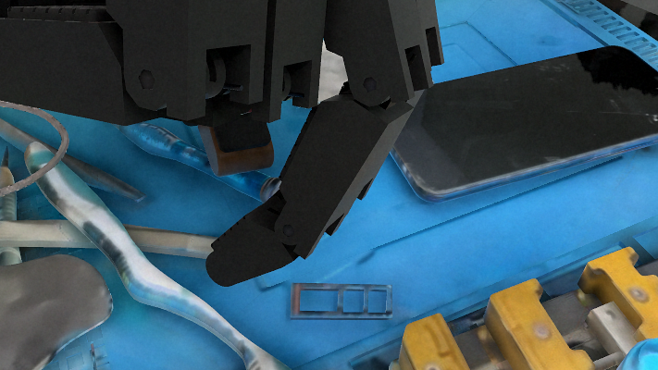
In the actual world, the black mobile phone located at (557, 109) is how far from the thin grey cable located at (61, 150)?
(a) 107 millimetres
(b) 234 millimetres

(b)

Guess how far pixel (482, 261) is from the lens.
(a) 476 millimetres
(b) 920 millimetres
(c) 247 millimetres

(c)

does the camera sit more than 100 millimetres from the black mobile phone located at (557, 109)
(a) Yes
(b) No

(a)

Where along the depth axis is the thin grey cable located at (61, 150), counting from the camera?
(a) 472 millimetres
(b) 142 millimetres
(c) 259 millimetres
(d) 78 millimetres

(c)

What's the spatial distance between pixel (302, 26) and pixel (239, 348)?
(a) 45 millimetres
(b) 28 millimetres
(c) 113 millimetres
(d) 71 millimetres

(c)

When you look at this picture and think about how far things are from the camera, which would you say is nearer, pixel (569, 240) or pixel (203, 62)?
(a) pixel (569, 240)
(b) pixel (203, 62)

(b)

Distance of pixel (650, 161) from camera < 690 millimetres?
(a) No
(b) Yes

(b)

